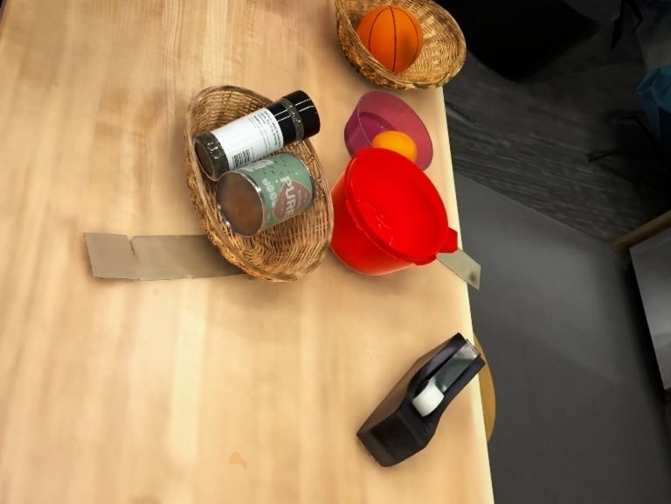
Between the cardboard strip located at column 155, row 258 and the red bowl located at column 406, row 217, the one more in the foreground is the cardboard strip.
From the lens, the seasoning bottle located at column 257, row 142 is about 0.81 meters away.
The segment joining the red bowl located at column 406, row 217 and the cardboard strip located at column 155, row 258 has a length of 0.33 meters.
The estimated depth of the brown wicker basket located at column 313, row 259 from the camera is 0.81 meters.
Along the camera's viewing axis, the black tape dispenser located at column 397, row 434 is 0.78 meters out.
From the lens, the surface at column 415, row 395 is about 0.82 meters away.
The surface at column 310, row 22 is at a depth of 1.08 meters.
